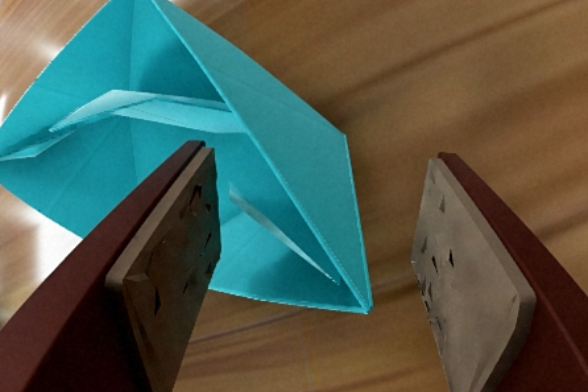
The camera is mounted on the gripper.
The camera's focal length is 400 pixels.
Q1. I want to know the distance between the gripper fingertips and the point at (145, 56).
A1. 9.9 centimetres

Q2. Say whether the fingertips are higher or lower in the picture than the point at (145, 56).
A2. lower

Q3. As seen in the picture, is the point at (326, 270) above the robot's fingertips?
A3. no

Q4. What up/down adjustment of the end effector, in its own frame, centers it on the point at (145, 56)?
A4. up 2.3 centimetres

